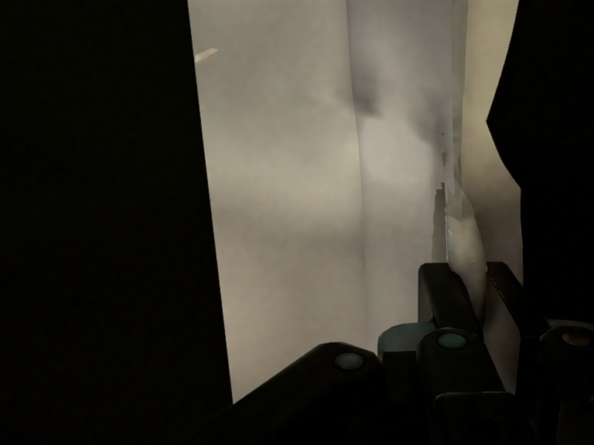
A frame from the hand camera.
Prompt: depth of pixel 8,439
Report lengths in centimetres. Use a full sentence.
Response: In this image, the depth of pixel 8,439 is roughly 22.6 cm.

Prompt: Estimate the real-world distance between pixel 8,439 and pixel 445,56. Report lengths in centimetres. Use a full sentence.
Response: From pixel 8,439 to pixel 445,56 it is 17.8 cm.

Prompt: What distance separates pixel 445,56 from the camera? Report lengths in centimetres. Use a full sentence.
Response: The depth of pixel 445,56 is 15.2 cm.

Prompt: Now determine: pixel 110,412 or pixel 104,39, which is farther from the camera? Use a full sentence.
Response: Of pixel 110,412 and pixel 104,39, the one sitting further away is pixel 110,412.

Prompt: i need the depth for pixel 403,172
Report lengths in centimetres. Use a full sentence.
Response: Pixel 403,172 is at a depth of 17.7 cm.

